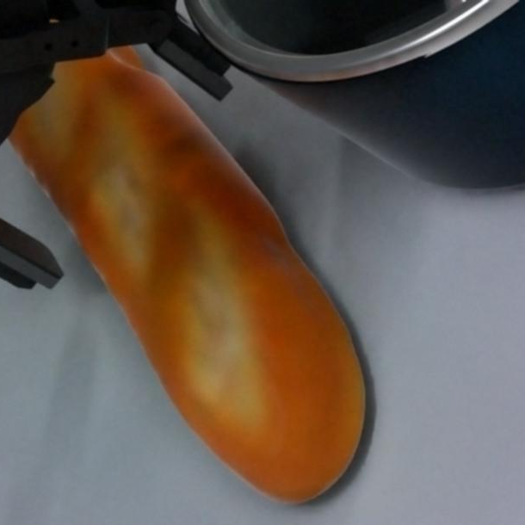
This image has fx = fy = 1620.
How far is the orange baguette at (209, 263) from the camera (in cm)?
54.6
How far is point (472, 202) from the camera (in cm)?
49.9
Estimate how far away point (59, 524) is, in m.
0.573
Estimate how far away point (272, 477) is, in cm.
48.5
